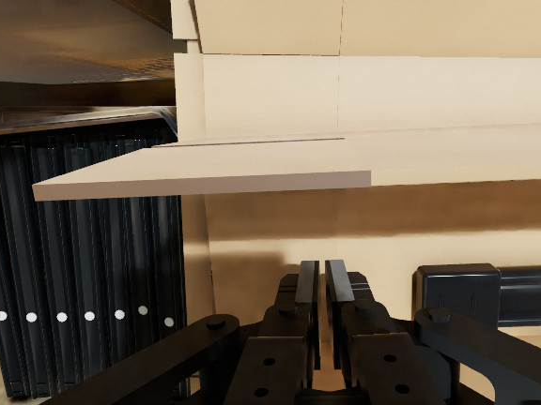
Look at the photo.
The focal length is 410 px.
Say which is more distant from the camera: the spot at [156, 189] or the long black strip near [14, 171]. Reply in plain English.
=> When the spot at [156, 189] and the long black strip near [14, 171] are compared by camera distance, the farther is the long black strip near [14, 171].
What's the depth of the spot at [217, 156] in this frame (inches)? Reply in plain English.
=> The depth of the spot at [217, 156] is 3.7 in.
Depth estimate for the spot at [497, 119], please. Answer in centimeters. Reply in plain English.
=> The distance from the camera to the spot at [497, 119] is 16.8 cm.
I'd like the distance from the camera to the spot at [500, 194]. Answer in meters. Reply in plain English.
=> The distance between the lens and the spot at [500, 194] is 0.172 m.
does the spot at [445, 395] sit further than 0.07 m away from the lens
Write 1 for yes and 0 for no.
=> 1
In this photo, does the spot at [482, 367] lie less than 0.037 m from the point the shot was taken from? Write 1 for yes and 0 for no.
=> 0
